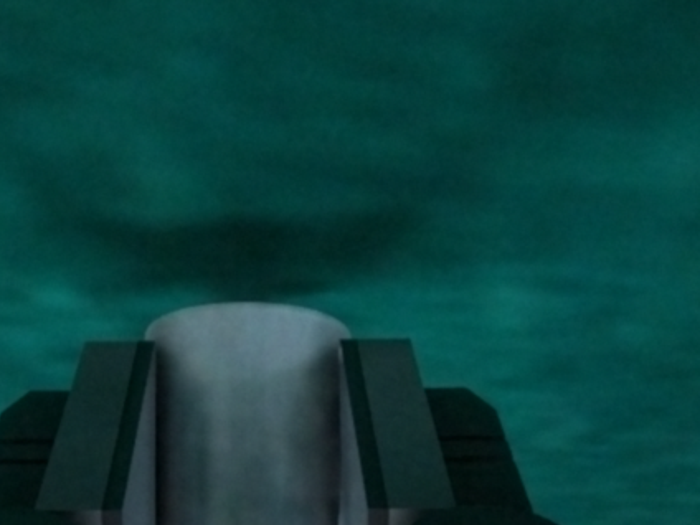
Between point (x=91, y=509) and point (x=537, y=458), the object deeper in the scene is point (x=537, y=458).
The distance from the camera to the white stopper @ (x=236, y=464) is 14.6 centimetres.
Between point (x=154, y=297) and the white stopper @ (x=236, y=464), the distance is 2.9 centimetres.
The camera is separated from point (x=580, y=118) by 13.7 centimetres.
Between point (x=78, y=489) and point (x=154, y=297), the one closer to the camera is point (x=78, y=489).
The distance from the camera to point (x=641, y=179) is 14.7 centimetres.
